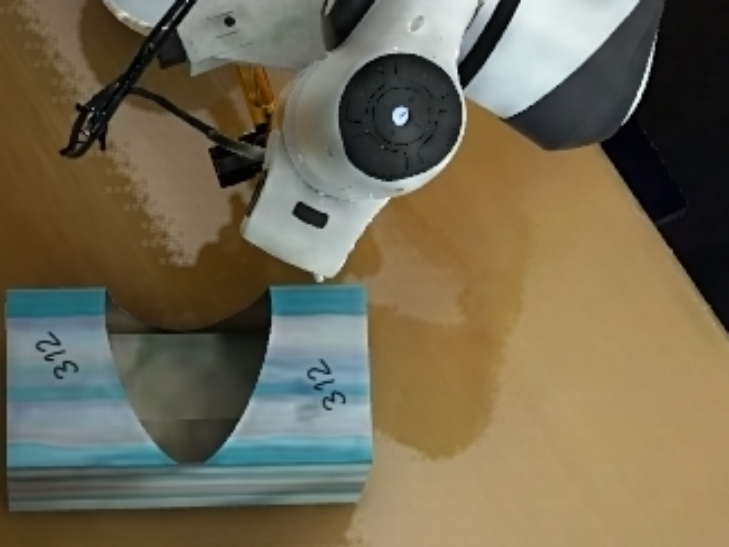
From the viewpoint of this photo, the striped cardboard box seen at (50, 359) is 1.78 m away.
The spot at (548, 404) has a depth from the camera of 1.91 m.
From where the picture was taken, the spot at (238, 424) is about 1.78 m away.
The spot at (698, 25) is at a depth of 2.92 m.
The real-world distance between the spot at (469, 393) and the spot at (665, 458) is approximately 0.14 m.
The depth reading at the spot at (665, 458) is 1.90 m.
